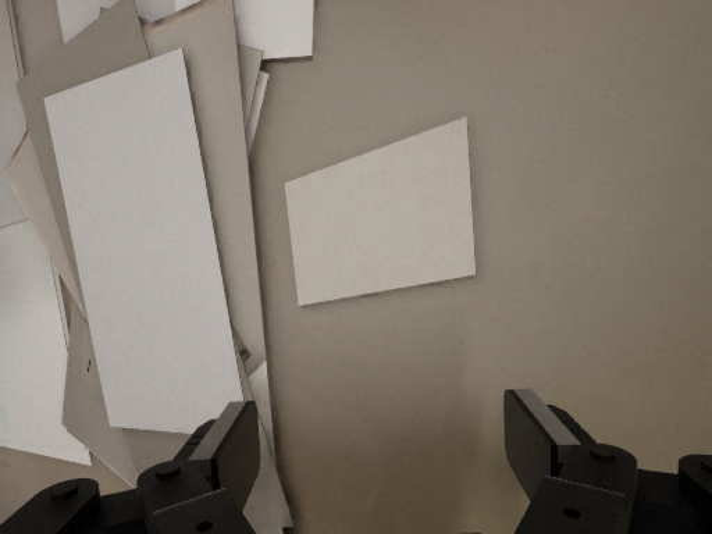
- depth of the white card located at column 104, row 124: 31.5 centimeters
- the spot at pixel column 387, row 501 camera range: 26.8 centimeters
- the spot at pixel column 299, row 39/the spot at pixel column 91, row 217 farther from lens: the spot at pixel column 91, row 217
